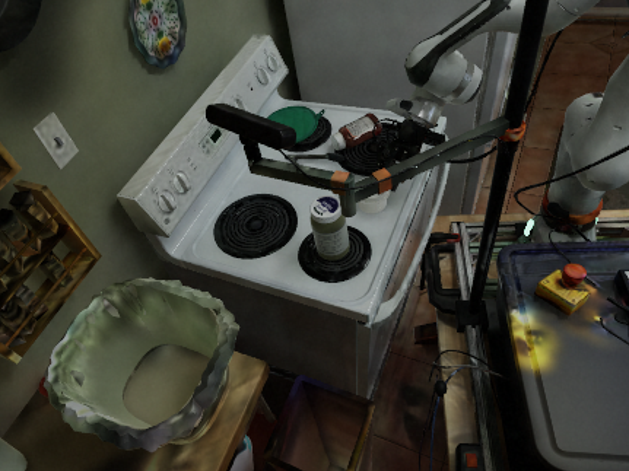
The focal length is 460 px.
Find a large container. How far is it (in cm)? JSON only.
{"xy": [105, 363], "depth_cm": 101.5}
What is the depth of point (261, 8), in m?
1.634
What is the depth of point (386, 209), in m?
1.275
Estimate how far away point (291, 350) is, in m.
1.486
